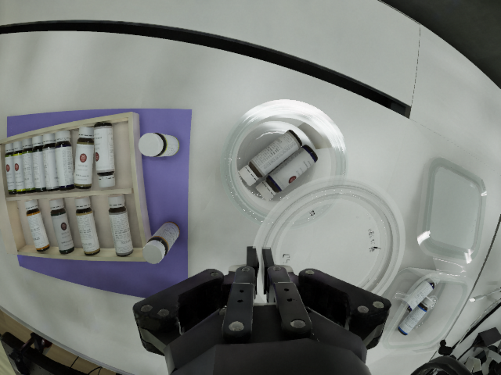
How wide should I open the fingers to get around the blue banded white vial at <290, 172>?
Around 23 millimeters.
distance from the white vial at <38, 187> to the blue banded white vial at <290, 172>?
Around 336 millimeters.
I need the length of the blue banded white vial at <290, 172>.
Around 64 millimeters.
